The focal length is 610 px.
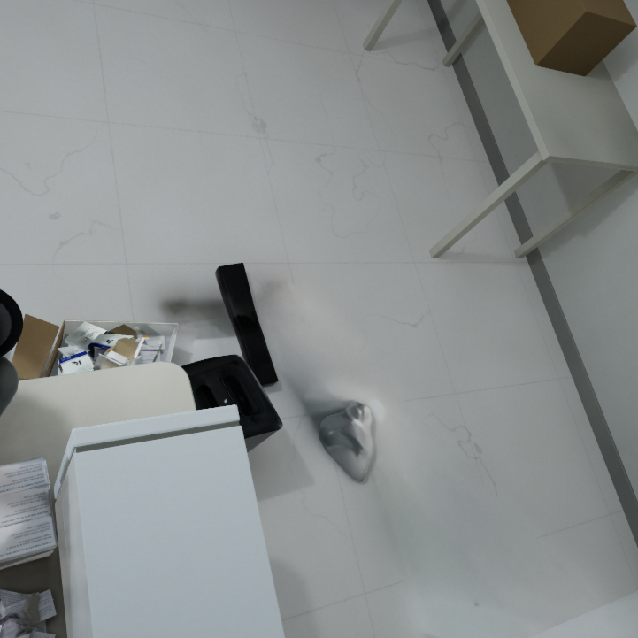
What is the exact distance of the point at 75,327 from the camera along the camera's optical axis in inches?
71.69

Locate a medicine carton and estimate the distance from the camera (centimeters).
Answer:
(3, 541), 83.8 centimeters

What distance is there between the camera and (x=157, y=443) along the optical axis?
0.741 meters

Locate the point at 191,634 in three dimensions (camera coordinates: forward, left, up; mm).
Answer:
(674, 137, -341)

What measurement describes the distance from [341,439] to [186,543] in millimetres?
1403

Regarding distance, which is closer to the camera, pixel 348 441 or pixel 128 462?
pixel 128 462

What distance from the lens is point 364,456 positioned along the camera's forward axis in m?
2.088

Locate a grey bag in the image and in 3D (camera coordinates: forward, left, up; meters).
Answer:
(342, 433), at (2.091, -0.083, -0.393)

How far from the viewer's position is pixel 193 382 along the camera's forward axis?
5.648 feet

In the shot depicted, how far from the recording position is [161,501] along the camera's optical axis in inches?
28.22

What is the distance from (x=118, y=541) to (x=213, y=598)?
12.4cm

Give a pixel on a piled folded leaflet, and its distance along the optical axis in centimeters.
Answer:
(14, 633), 92.2 centimeters

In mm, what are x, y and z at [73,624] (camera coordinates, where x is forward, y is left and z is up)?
(834, 323, -404)

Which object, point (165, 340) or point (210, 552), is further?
point (165, 340)

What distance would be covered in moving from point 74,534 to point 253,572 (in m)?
0.218

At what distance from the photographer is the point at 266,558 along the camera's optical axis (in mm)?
736

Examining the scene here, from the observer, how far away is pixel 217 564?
2.338ft

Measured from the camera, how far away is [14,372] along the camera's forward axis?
2.402 feet

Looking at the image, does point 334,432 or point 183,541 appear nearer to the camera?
point 183,541

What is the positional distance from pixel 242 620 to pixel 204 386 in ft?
3.480
